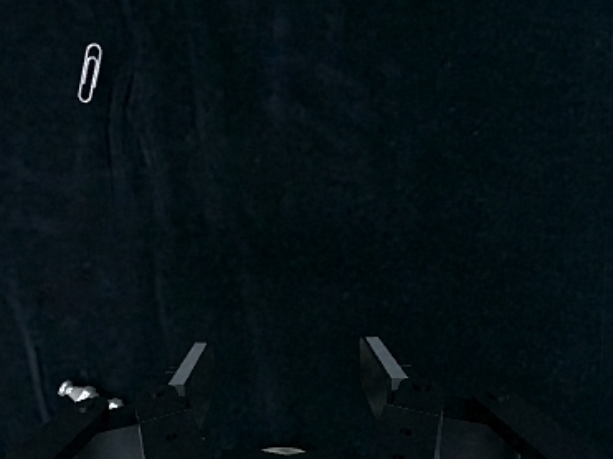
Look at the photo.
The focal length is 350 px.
Query: What's the camera's distance to the spot at pixel (184, 423)?
Result: Approximately 7.7cm.
Query: Distance between the spot at pixel (114, 263) and the spot at pixel (147, 392) please
Result: Approximately 9.9cm.
Query: If you stretched a string from the spot at pixel (339, 342) straight to the spot at pixel (240, 60), how long would it be?
Result: Approximately 14.9cm.
Query: How far is the spot at pixel (332, 86) from where the picture was taken?
Result: Approximately 17.5cm.
Query: Camera distance of the spot at pixel (147, 392)?
Result: Approximately 9.7cm.
Query: What distance is there between the spot at pixel (332, 86) and the spot at pixel (184, 423)?
Result: Approximately 15.5cm.
Query: How far into the scene is the spot at pixel (240, 60), counting from the camera?
Result: Approximately 17.2cm.
